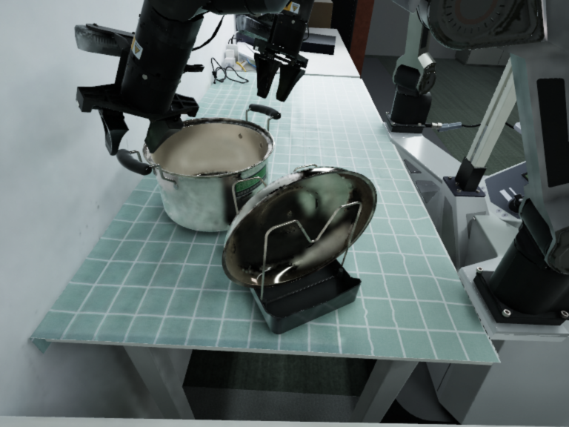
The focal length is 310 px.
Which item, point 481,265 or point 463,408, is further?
point 463,408

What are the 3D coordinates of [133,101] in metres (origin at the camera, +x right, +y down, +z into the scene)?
(-0.175, -0.130, 0.364)

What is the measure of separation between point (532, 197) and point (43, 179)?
2.007 ft

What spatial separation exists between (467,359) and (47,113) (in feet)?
2.07

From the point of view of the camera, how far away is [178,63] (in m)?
0.34

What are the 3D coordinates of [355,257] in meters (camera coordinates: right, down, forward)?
(0.120, 0.074, 0.524)

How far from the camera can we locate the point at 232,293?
18.10 inches

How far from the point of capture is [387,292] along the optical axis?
471mm

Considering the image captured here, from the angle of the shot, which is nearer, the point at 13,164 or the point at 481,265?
the point at 13,164

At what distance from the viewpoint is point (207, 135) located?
0.65 metres

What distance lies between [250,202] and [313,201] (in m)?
0.13

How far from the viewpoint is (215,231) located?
0.56 meters

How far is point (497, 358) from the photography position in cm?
39.8

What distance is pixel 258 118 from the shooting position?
3.165ft

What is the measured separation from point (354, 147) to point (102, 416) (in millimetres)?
807

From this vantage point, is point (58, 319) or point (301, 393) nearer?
point (58, 319)

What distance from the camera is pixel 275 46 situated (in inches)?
21.53
